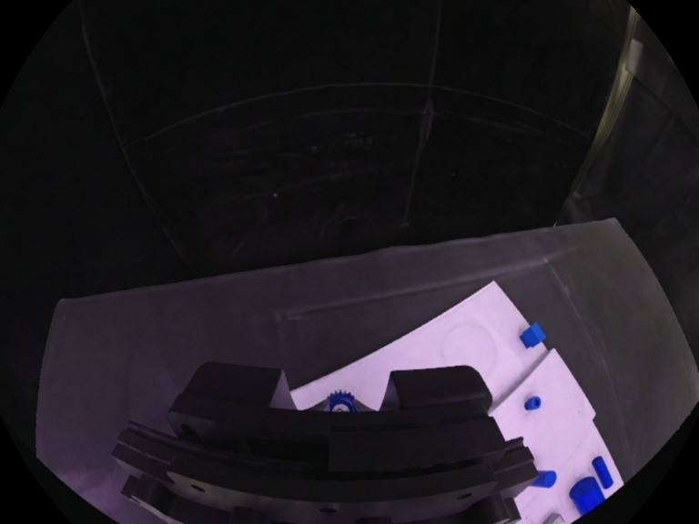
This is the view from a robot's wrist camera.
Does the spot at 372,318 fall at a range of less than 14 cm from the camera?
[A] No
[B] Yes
[A]
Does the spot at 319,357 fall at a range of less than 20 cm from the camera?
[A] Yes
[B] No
[B]
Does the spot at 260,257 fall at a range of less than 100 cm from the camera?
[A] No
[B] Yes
[B]
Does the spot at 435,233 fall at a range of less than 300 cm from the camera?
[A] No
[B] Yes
[B]
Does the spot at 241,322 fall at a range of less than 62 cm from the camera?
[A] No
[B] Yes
[B]
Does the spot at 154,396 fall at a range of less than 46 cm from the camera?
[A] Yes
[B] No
[A]
